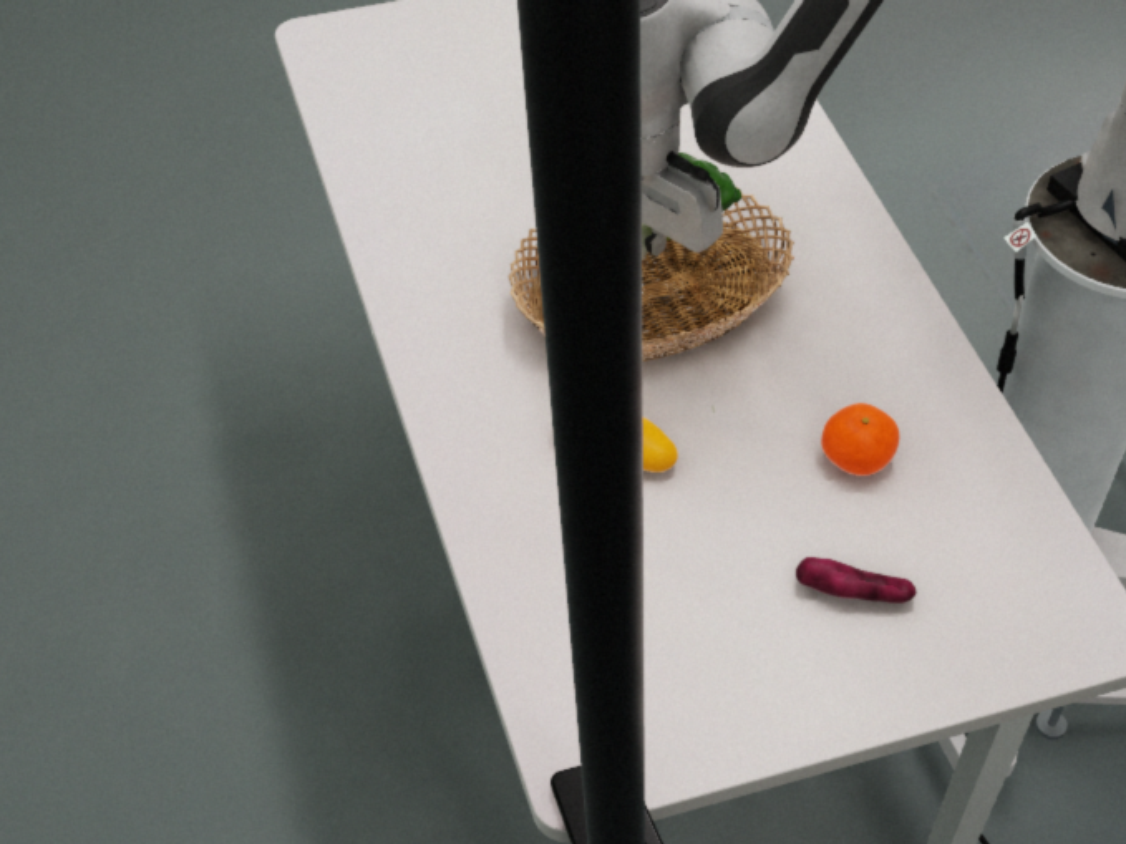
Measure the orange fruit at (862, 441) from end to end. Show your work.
Physical span ~ 7.3 cm
Opposite edges: (834, 413), (887, 465)
Apparent span = sqrt((887 - 834)**2 + (465 - 413)**2) = 74 px
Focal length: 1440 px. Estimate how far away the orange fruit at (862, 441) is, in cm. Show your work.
Depth = focal length * physical span / apparent span = 1440 * 7.3 / 74 = 142.1 cm
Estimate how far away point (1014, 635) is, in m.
1.32
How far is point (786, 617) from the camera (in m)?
1.33
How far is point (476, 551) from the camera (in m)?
1.38
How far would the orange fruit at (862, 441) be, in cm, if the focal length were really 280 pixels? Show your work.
Depth = focal length * physical span / apparent span = 280 * 7.3 / 74 = 27.6 cm
